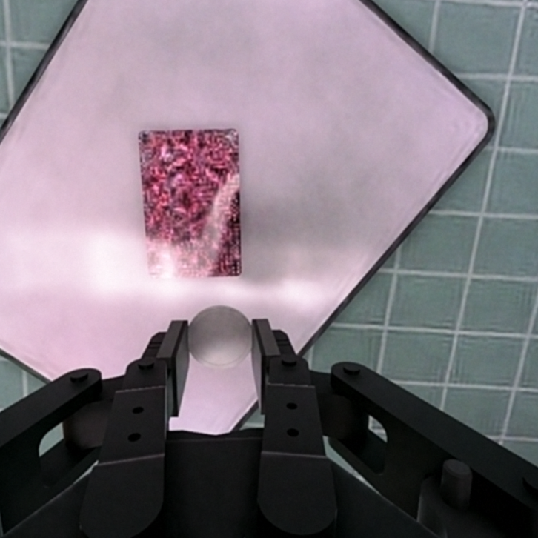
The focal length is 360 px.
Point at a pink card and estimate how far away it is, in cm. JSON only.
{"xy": [200, 218], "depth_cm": 21.3}
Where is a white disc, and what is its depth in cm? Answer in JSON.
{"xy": [221, 345], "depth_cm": 15.5}
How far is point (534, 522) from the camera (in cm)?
6.1
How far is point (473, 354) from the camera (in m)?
0.240
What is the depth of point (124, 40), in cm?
19.6
